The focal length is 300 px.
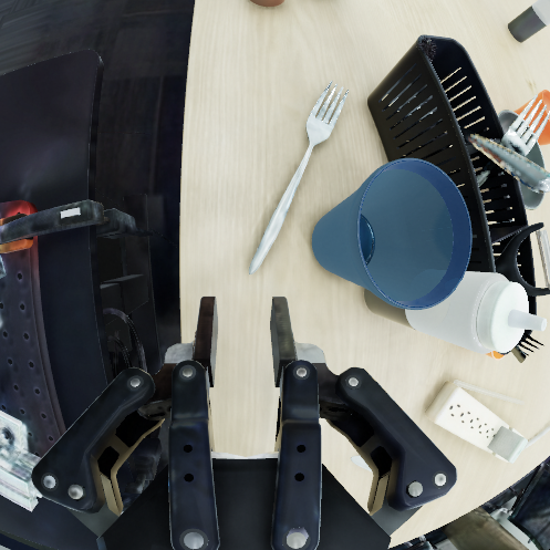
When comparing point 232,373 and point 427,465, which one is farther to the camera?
point 232,373

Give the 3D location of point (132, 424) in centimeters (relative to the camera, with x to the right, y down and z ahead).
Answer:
(-5.4, 6.1, 9.9)

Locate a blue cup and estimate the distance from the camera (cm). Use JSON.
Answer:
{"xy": [408, 218], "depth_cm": 21.2}

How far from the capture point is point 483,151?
0.503 feet

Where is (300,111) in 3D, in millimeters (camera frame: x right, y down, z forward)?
(28, -156, 256)

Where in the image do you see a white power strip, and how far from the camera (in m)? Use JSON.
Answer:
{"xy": [479, 419], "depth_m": 0.296}

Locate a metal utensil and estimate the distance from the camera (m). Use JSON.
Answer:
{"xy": [320, 133], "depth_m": 0.256}

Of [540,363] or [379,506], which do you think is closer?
[379,506]

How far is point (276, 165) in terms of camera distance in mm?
255

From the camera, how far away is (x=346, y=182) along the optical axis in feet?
0.879

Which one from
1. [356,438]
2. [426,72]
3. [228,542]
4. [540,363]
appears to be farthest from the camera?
[540,363]

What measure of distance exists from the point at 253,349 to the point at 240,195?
0.449 feet

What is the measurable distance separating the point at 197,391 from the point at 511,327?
16.1 centimetres

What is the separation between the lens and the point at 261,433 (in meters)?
0.271

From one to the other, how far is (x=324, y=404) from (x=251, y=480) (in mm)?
39

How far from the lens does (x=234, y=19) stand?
0.773 ft

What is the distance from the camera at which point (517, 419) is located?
0.356 m

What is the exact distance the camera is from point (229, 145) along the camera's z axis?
0.246 meters

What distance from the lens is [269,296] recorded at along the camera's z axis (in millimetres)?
262

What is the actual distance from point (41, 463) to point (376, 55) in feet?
1.383
